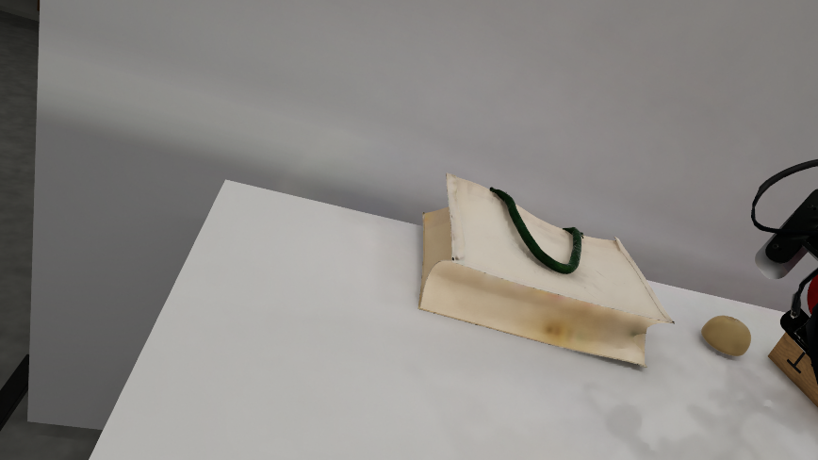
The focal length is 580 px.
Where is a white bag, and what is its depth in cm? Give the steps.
Position in the image: (512, 287)
Edge pixels: (423, 238), (660, 303)
Size in the image = √((660 − 423)² + (303 − 238)²) = 246 px
True size ≈ 34.4 cm
Distance = focal length × true size ÷ size in the image = 580 × 34.4 ÷ 246 = 81.1 cm
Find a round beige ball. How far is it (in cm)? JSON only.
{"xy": [739, 336], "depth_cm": 86.7}
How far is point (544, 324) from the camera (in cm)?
76.2
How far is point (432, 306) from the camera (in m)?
0.725
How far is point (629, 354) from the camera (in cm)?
77.3
